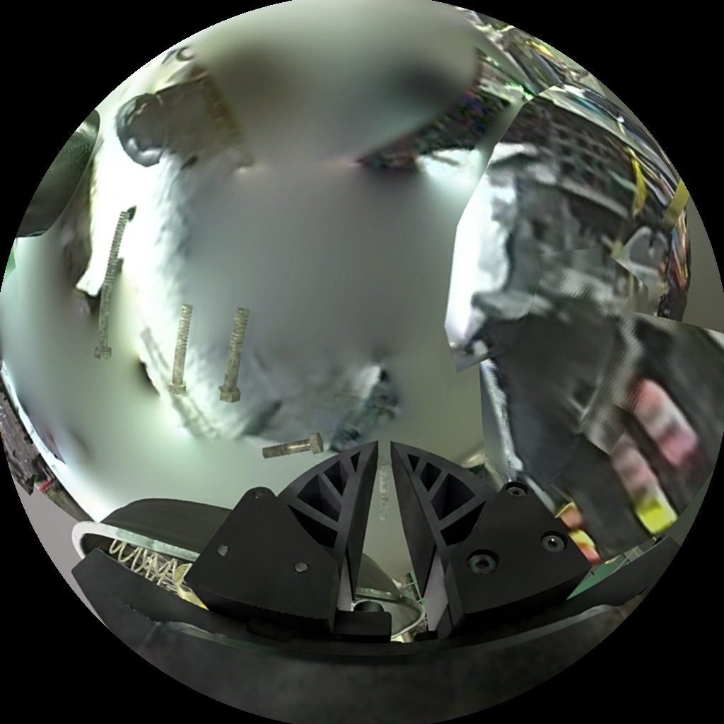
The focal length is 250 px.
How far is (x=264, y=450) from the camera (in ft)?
0.344

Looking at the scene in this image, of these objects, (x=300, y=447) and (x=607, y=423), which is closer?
(x=607, y=423)

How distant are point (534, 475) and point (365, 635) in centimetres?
9.8

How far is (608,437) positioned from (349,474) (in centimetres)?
8.6

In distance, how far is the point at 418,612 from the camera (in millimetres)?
97

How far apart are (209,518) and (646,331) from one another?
0.174 meters

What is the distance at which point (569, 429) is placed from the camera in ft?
0.209

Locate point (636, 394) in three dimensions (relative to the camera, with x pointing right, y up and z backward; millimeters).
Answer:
(79, -9, -42)

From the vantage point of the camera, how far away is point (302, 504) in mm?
58

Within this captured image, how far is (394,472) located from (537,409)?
6.3cm

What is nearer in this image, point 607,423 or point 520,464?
point 607,423

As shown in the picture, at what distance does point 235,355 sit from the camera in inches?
3.44

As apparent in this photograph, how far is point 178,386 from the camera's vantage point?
0.086 m

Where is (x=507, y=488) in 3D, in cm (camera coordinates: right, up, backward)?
(3.6, -3.1, -5.1)

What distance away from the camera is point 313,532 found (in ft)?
0.177

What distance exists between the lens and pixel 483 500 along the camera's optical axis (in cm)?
5.4
